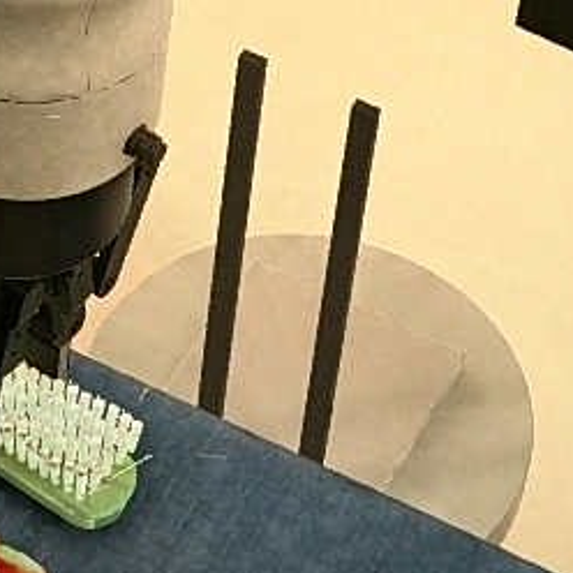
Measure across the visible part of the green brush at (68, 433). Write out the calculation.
True size ≈ 4.1 cm
Edges: (36, 498), (89, 392)
Size in pixels = √((89 − 36)² + (498 − 392)²) = 119 px
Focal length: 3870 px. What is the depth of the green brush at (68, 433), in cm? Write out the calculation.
Depth = focal length × true size / size in pixels = 3870 × 4.1 / 119 = 133.3 cm
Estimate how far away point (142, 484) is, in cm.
134.6
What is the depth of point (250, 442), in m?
1.362
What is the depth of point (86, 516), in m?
1.321
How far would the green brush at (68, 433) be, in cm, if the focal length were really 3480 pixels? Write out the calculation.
Depth = focal length × true size / size in pixels = 3480 × 4.1 / 119 = 119.9 cm
